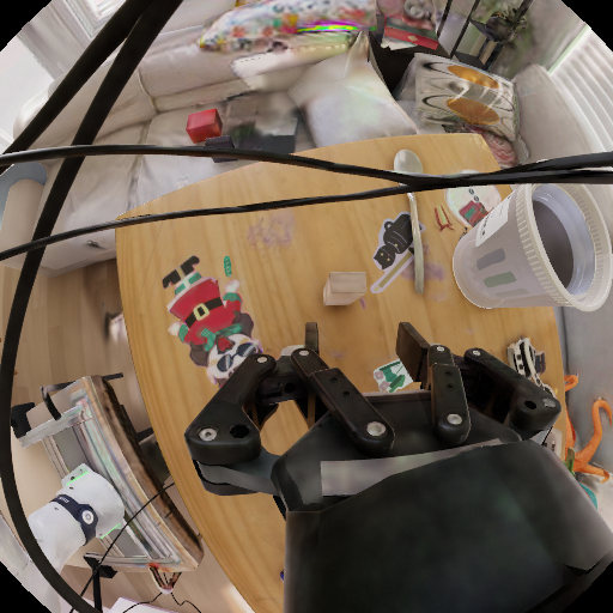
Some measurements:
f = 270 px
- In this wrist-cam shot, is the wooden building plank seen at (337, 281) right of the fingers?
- no
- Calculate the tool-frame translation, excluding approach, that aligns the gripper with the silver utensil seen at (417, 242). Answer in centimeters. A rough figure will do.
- right: 8 centimeters; up: 5 centimeters
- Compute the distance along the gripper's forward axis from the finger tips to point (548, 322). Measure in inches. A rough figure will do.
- 3 inches
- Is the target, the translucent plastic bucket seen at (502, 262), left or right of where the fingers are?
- right
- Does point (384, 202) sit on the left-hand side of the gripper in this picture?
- no
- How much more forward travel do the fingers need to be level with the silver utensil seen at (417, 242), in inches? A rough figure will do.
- 4 inches
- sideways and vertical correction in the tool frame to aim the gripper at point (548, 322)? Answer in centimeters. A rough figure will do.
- right: 28 centimeters; down: 3 centimeters
